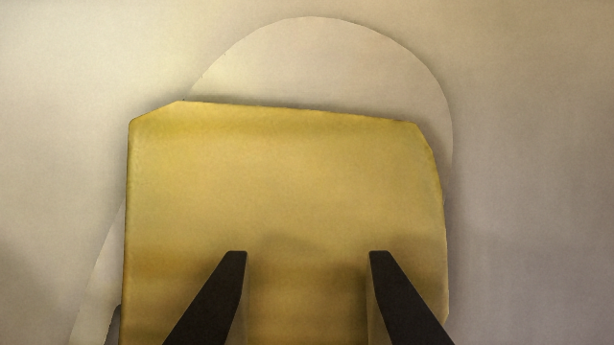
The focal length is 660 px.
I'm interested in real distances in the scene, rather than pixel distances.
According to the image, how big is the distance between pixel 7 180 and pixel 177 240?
0.043 metres

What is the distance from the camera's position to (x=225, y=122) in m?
0.139

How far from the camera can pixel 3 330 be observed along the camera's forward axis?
150mm

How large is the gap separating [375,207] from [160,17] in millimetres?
63

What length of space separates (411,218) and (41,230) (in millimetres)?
83

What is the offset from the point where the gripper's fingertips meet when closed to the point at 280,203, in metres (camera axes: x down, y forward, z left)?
(-0.013, 0.005, 0.006)

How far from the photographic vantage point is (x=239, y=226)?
14.0 cm

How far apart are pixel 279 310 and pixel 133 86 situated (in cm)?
5.9

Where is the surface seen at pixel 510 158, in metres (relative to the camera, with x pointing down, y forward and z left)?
(-0.003, 0.148, -0.046)

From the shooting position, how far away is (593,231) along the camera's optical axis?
148 millimetres

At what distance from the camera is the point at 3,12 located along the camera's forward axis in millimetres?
146

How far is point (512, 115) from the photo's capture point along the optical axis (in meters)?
0.147

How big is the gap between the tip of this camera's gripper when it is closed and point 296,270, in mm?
7

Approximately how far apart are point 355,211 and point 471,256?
3.0 centimetres

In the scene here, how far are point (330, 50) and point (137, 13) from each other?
4.4cm

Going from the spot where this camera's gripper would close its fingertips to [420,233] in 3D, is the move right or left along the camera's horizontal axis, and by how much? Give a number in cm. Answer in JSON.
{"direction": "right", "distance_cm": 2.4}

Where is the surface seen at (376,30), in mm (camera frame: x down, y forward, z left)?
(-32, 146, -15)

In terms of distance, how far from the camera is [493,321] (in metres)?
0.150

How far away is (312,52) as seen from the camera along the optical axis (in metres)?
0.143

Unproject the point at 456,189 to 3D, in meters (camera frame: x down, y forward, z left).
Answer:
(0.004, 0.148, -0.034)

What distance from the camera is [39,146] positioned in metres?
0.148
